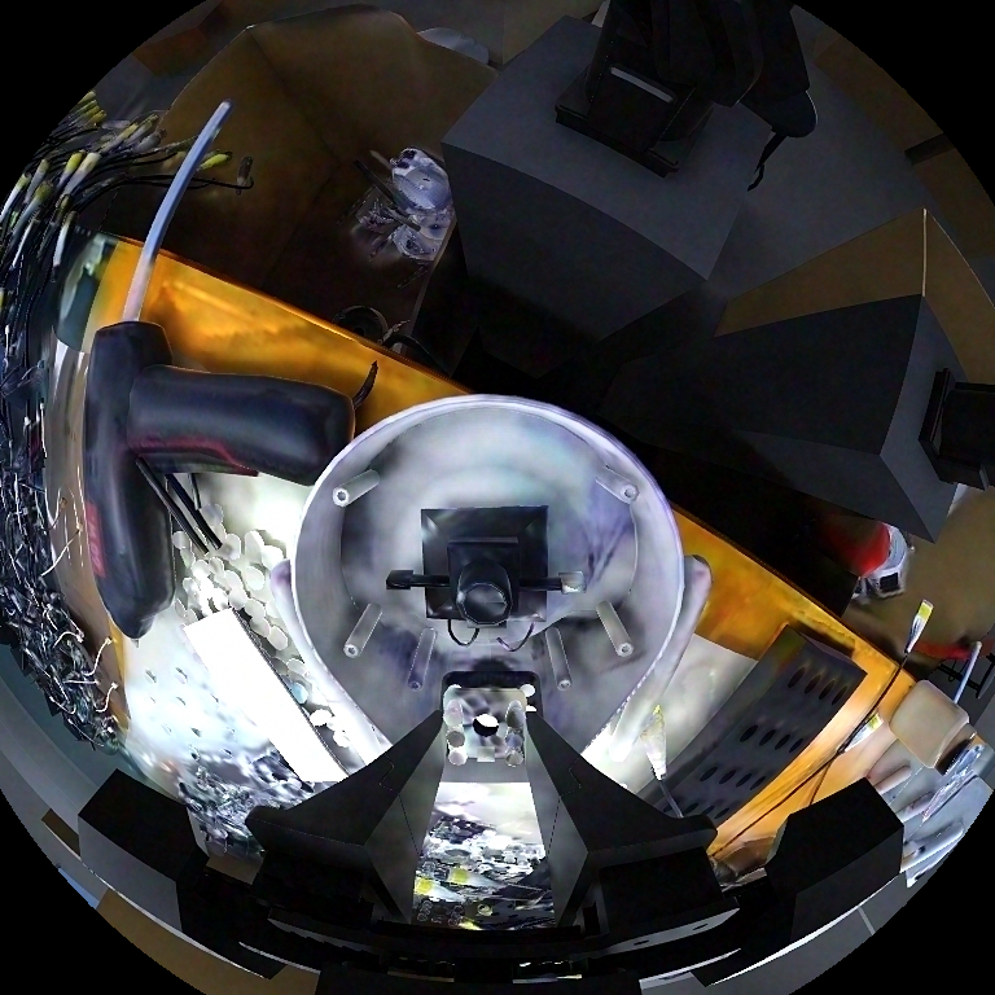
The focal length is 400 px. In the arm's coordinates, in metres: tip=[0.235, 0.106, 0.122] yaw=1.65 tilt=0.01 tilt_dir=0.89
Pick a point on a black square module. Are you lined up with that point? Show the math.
Black square module: pixel (505, 568)
Going straight down, the gripper lands at: (490, 636)
Offset right in the picture ≈ 0.004 m
Offset up in the picture ≈ 0.056 m
Picture right, in the arm's axes = (cos(yaw), sin(yaw)) = (cos(1.65), sin(1.65)) = (-0.079, 0.997)
Picture up, in the arm's axes = (-sin(yaw), cos(yaw)) = (-0.997, -0.079)
Move = offset right × picture right + offset up × picture up = 0.004 × (-0.079, 0.997) + 0.056 × (-0.997, -0.079) = (-0.056, 0.000) m
New position = tip + move = (0.235, 0.106) + (-0.056, 0.000) = (0.179, 0.106) m
Distance to move = √((-0.056)² + 0.000²) = 0.056 m
Lined up (within 0.02 m)? 0.056 ≥ 0.02, so no
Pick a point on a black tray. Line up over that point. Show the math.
Black tray: pixel (762, 733)
Going straight down, the gripper lands at: (490, 636)
Offset right in the picture ≈ 0.170 m
Offset up in the picture ≈ -0.082 m
Picture right, in the arm's axes = (cos(yaw), sin(yaw)) = (cos(1.65), sin(1.65)) = (-0.079, 0.997)
Picture up, in the arm's axes = (-sin(yaw), cos(yaw)) = (-0.997, -0.079)
Move = offset right × picture right + offset up × picture up = 0.170 × (-0.079, 0.997) + (-0.082) × (-0.997, -0.079) = (0.068, 0.176) m
New position = tip + move = (0.235, 0.106) + (0.068, 0.176) = (0.303, 0.282) m
Distance to move = √(0.068² + 0.176²) = 0.189 m
Lined up to begin with (within 0.02 m)? 0.189 ≥ 0.02, so no
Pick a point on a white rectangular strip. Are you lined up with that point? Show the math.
White rectangular strip: pixel (235, 656)
Going straight down, the gripper lands at: (490, 636)
Offset right in the picture ≈ -0.145 m
Offset up in the picture ≈ -0.026 m
Picture right, in the arm's axes = (cos(yaw), sin(yaw)) = (cos(1.65), sin(1.65)) = (-0.079, 0.997)
Picture up, in the arm's axes = (-sin(yaw), cos(yaw)) = (-0.997, -0.079)
Move = offset right × picture right + offset up × picture up = -0.145 × (-0.079, 0.997) + (-0.026) × (-0.997, -0.079) = (0.037, -0.143) m
New position = tip + move = (0.235, 0.106) + (0.037, -0.143) = (0.272, -0.037) m
Distance to move = √(0.037² + (-0.143)²) = 0.148 m
Lined up (within 0.02 m)? 0.148 ≥ 0.02, so no
